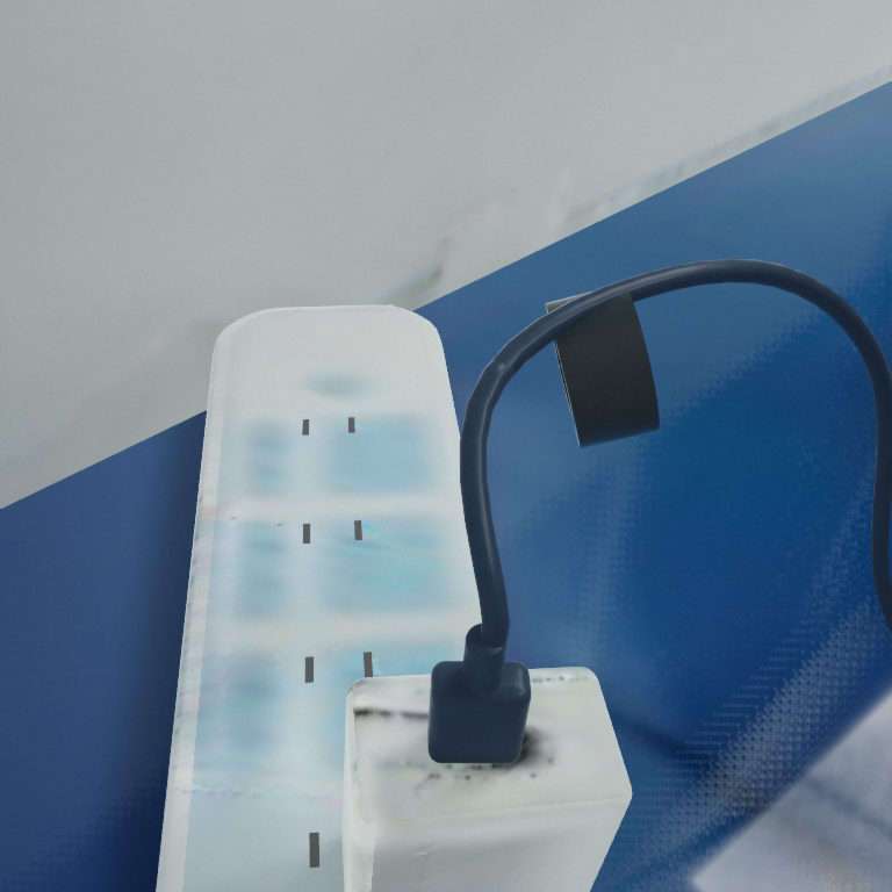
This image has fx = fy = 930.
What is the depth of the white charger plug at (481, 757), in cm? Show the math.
Real size ≈ 4.2 cm
Opposite edges: (345, 757), (622, 757)
Size in pixels = 622 - 345 = 277 px
Distance = focal length × real size / size in pixels = 930 × 4.2 / 277 = 14.1 cm
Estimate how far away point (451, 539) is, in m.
0.246
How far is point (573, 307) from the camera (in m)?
0.133
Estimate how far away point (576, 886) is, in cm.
15.6
